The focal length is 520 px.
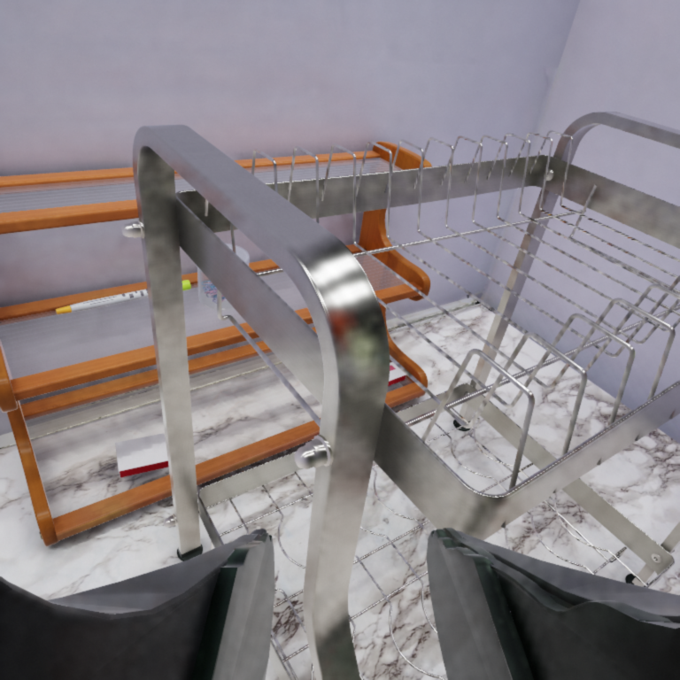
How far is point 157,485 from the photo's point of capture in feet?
1.791

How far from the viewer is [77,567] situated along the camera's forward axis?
49.3 cm

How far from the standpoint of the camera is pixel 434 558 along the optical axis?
108mm

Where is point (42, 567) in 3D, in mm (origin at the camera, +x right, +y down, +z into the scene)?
(-278, 213, 488)

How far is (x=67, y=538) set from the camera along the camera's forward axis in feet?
1.686

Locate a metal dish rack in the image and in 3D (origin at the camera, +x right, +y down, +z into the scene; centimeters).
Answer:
[297,244], at (-1.3, -3.0, 16.3)

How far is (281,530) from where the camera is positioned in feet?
1.807

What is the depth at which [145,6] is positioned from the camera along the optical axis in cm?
47.5

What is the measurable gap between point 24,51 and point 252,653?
1.744 ft

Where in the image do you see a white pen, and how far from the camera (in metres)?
[71, 307], 0.546 metres

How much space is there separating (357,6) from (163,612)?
2.193 feet

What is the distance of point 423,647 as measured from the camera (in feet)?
1.553

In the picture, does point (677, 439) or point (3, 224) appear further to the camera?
point (677, 439)

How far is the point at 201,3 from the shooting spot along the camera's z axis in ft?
1.636

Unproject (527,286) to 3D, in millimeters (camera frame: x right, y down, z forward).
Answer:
(345, -99, 961)

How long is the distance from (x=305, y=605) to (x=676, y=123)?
2.537 feet

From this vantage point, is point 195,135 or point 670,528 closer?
point 195,135

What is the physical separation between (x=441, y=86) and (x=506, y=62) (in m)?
0.121

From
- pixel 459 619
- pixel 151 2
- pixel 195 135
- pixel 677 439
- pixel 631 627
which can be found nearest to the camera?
pixel 631 627
